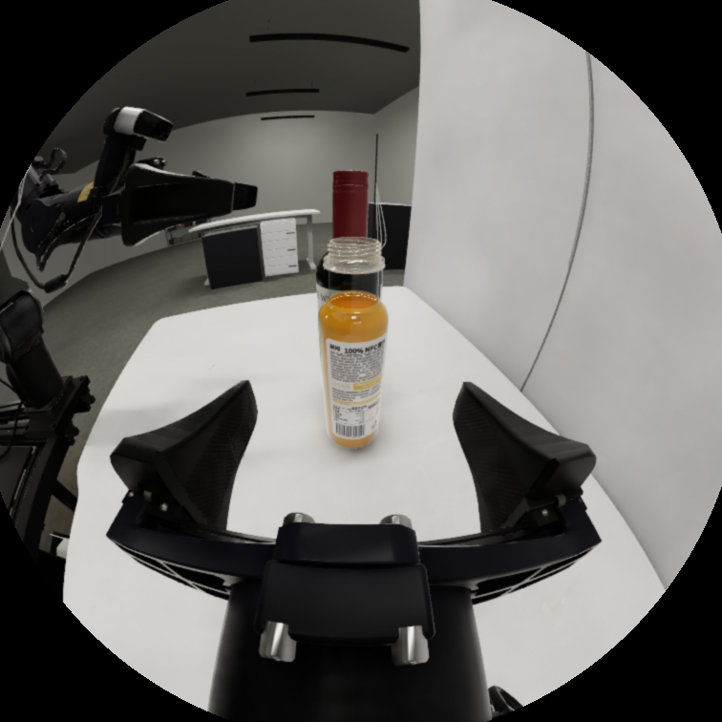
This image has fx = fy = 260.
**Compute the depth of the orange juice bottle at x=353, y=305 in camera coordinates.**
~17 cm

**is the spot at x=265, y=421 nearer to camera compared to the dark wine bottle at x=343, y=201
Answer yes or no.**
no

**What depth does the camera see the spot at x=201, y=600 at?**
~11 cm

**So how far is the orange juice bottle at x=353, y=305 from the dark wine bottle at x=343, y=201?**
~9 cm

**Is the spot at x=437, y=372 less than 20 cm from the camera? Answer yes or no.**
no

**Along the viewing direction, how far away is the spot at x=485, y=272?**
~35 cm

